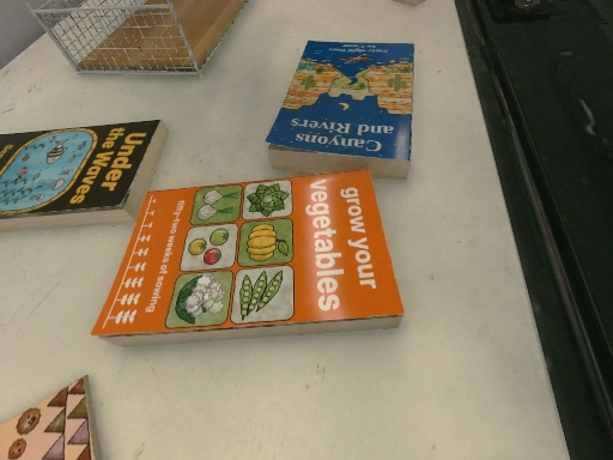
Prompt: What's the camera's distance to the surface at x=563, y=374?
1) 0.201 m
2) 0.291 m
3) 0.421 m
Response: 1

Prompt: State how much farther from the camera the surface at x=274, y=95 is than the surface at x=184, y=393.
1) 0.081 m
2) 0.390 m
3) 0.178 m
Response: 3

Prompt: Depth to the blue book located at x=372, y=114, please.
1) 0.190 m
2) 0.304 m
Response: 2

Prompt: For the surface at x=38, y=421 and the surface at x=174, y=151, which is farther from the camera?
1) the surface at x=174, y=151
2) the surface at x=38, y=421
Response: 1

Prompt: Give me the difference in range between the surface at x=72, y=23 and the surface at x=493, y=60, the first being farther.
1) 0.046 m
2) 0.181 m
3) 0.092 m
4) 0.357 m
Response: 2

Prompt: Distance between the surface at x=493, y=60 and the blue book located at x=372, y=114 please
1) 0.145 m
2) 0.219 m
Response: 2

